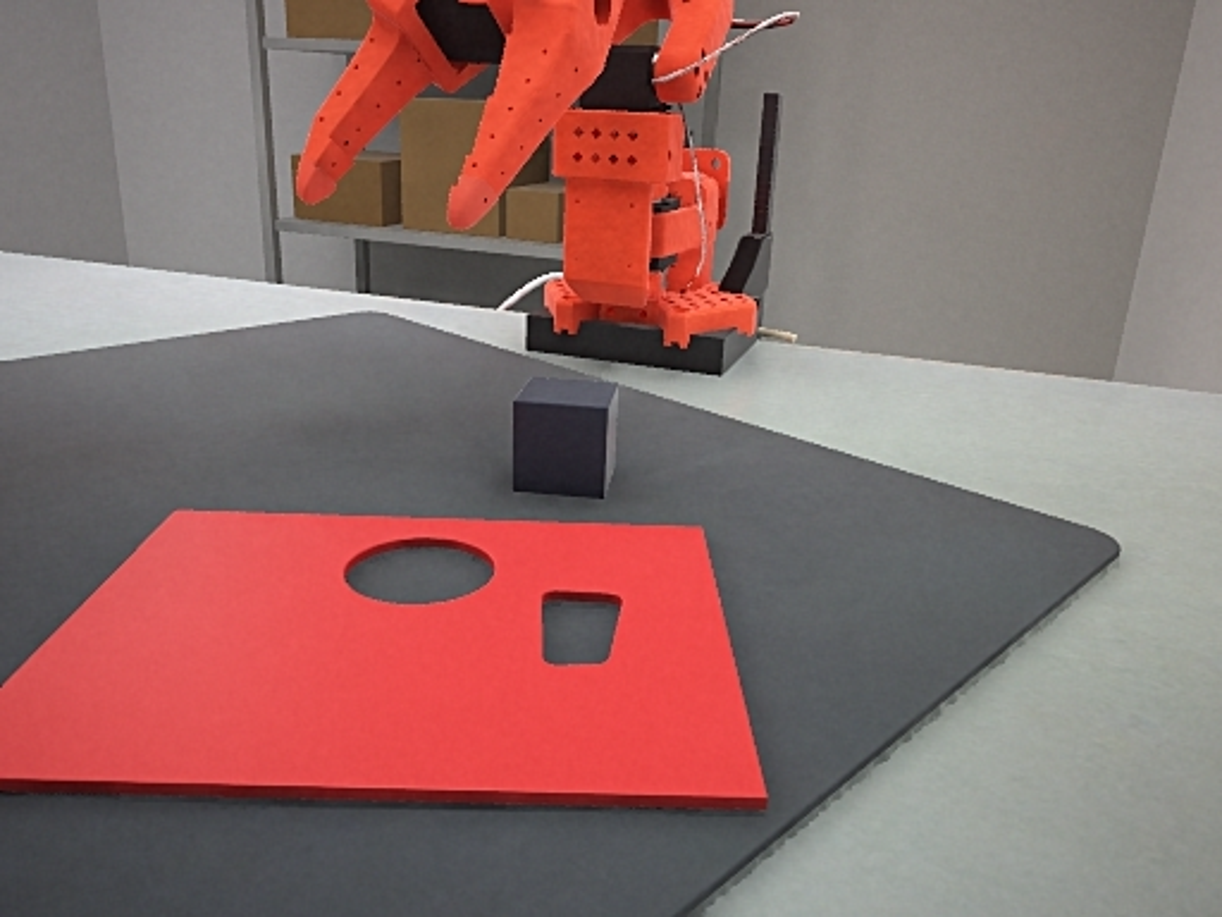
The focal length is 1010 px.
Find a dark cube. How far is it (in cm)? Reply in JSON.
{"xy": [578, 454], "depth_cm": 31.3}
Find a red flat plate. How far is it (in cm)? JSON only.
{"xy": [254, 667], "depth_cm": 21.4}
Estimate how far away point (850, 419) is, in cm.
41.9
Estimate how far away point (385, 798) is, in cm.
18.0
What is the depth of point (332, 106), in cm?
32.5
